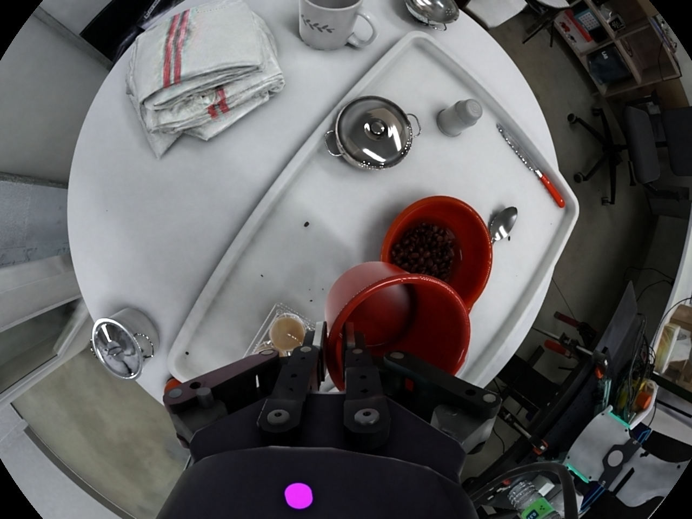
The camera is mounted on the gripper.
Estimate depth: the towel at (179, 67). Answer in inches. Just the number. 8.8
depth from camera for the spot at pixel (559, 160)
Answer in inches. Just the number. 47.5
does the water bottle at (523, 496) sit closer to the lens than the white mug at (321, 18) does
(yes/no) no
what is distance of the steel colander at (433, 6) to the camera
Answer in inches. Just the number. 12.5
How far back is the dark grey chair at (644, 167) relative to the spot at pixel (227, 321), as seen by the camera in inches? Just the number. 17.7
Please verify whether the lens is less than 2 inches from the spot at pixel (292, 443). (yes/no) no
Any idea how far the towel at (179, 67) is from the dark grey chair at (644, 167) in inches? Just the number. 76.7
